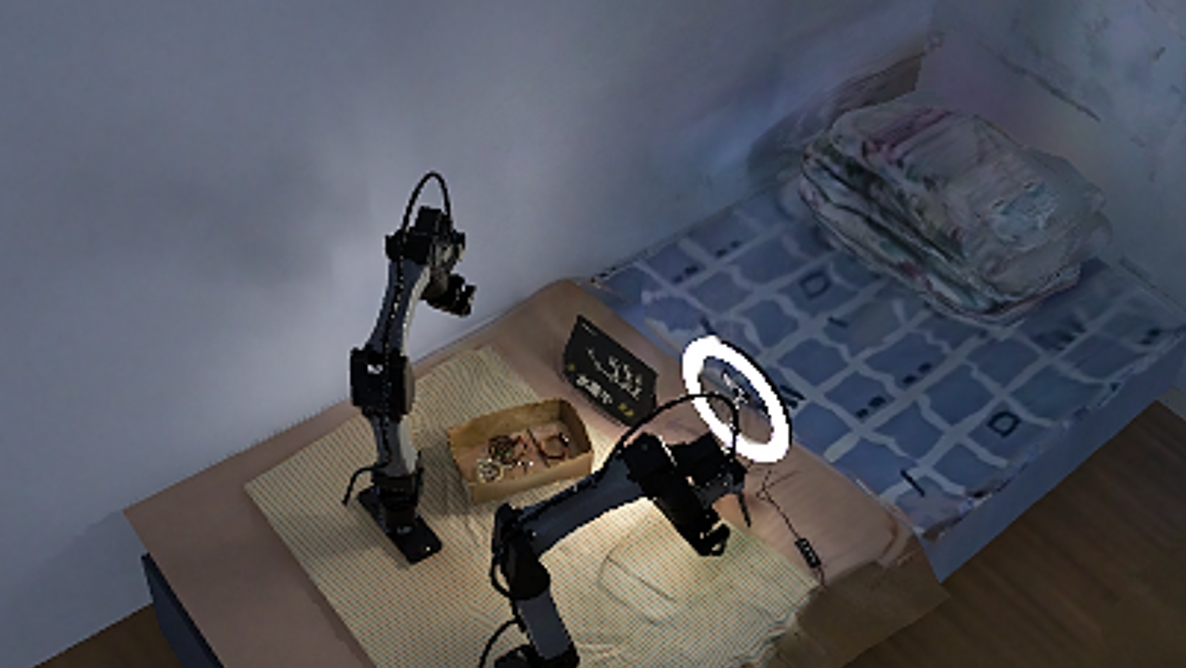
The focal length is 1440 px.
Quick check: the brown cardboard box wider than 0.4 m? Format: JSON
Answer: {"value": false}
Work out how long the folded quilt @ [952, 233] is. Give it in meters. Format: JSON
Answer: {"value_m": 0.68}
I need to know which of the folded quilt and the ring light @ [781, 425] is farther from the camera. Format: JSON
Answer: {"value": "folded quilt"}
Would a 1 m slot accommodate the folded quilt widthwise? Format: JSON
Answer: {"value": true}
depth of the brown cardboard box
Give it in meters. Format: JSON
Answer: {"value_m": 2.89}
